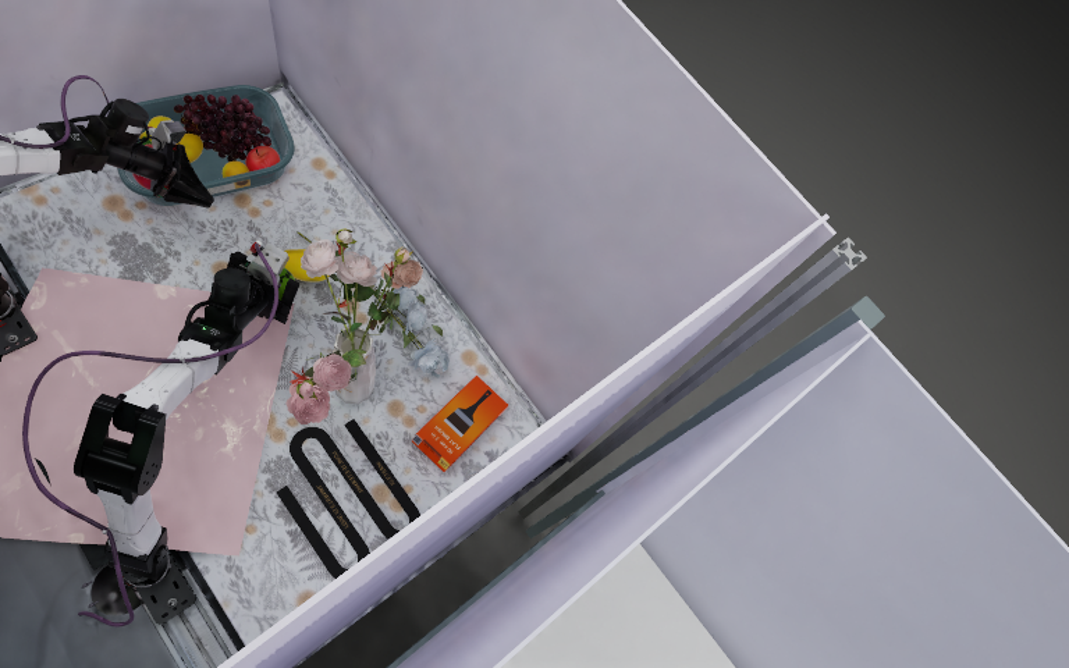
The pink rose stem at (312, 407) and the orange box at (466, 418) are 1.8 ft apart.
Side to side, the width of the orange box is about 0.3 ft.
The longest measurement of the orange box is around 0.7 ft.
